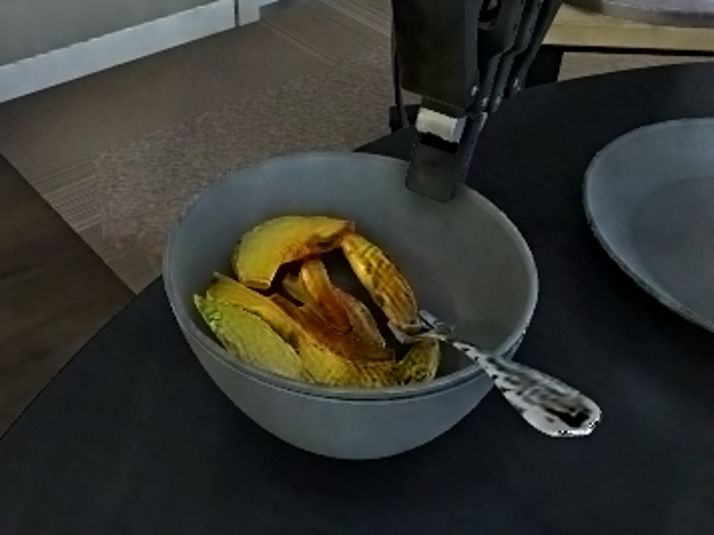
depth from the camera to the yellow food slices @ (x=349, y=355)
About 0.307 m.

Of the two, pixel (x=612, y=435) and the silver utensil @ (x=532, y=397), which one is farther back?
Pixel (x=612, y=435) sits farther back.

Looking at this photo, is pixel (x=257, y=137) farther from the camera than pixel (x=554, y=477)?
yes

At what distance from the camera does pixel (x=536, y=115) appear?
That's 0.526 m.

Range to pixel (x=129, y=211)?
1.661 m, roughly.

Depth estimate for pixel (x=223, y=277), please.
It's 0.316 m away.

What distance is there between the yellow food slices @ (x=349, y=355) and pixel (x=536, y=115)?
Approximately 0.285 m.

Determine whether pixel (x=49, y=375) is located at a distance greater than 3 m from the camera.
no

